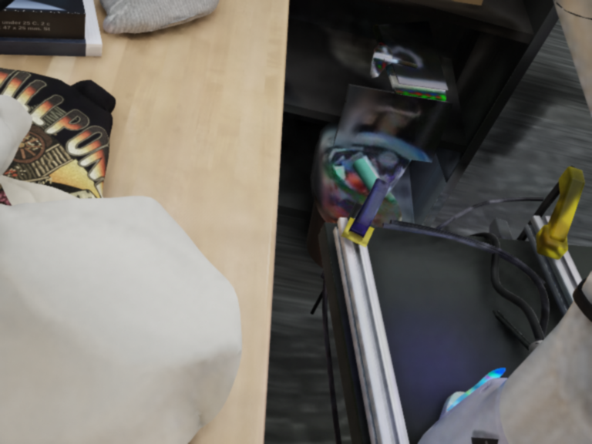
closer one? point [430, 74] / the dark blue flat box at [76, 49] the dark blue flat box at [76, 49]
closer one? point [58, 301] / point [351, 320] point [58, 301]
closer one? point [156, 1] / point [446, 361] point [446, 361]
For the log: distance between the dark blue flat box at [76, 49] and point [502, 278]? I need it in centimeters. 57.6 centimetres
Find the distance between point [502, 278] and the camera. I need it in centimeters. 78.6 centimetres
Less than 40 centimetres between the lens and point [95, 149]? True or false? false
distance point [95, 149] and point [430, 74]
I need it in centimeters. 125.3 centimetres
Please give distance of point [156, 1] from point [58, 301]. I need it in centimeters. 59.7 centimetres
